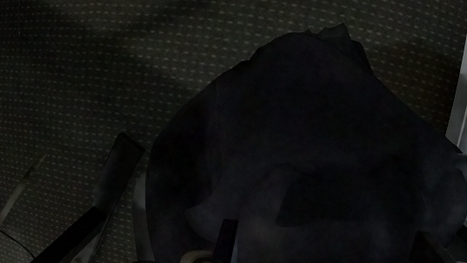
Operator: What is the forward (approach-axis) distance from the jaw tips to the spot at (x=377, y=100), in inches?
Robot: 2.8 inches more.
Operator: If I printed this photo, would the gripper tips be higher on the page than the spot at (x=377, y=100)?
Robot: No.
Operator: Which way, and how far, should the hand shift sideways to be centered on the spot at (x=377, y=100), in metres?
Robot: Looks like 0.045 metres right.
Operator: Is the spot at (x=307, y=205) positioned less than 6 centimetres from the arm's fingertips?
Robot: yes
